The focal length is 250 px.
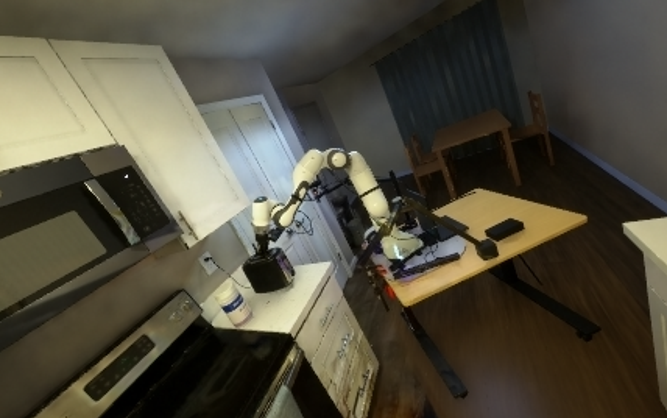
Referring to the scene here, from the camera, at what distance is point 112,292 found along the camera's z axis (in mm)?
1048

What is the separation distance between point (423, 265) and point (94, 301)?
151.5cm

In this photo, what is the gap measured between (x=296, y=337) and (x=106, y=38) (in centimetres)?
169.2

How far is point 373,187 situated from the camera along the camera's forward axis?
1.307 meters

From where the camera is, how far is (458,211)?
1698 mm

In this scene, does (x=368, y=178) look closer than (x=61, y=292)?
No

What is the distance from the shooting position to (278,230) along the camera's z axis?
129.2cm

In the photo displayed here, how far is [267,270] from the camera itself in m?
1.277

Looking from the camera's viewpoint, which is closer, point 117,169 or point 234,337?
point 117,169

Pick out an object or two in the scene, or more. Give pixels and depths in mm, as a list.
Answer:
- cabinet door (187, 180): 1140 mm
- cabinet drawer (337, 337): 1358 mm
- closet door (273, 155): 2208 mm
- black toaster (265, 278): 1294 mm

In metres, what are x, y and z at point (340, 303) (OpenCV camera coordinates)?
(0.023, 0.541, 1.448)

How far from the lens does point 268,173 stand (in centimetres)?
207.3

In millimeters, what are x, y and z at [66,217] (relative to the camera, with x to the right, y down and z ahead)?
(-836, 27, 698)

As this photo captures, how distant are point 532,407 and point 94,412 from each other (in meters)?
1.885

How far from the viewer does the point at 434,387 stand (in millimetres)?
1536

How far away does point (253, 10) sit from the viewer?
1558 millimetres

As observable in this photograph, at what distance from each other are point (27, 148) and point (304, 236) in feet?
5.930

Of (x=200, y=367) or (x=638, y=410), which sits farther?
(x=638, y=410)
